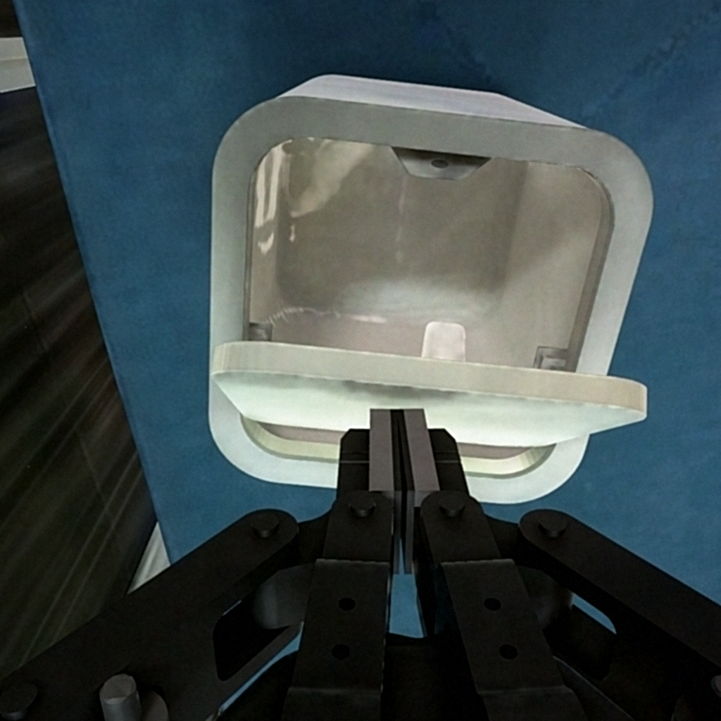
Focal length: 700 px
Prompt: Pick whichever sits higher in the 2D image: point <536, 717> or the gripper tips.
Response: the gripper tips

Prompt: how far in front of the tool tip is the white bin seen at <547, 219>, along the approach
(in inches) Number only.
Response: 6.8

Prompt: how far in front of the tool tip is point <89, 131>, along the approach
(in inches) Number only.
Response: 9.5

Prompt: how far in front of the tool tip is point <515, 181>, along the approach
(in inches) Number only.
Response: 9.1

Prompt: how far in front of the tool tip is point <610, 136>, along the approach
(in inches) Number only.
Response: 2.9

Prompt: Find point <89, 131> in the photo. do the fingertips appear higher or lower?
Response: lower

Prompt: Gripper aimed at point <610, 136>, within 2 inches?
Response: no

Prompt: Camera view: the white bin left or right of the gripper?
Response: right

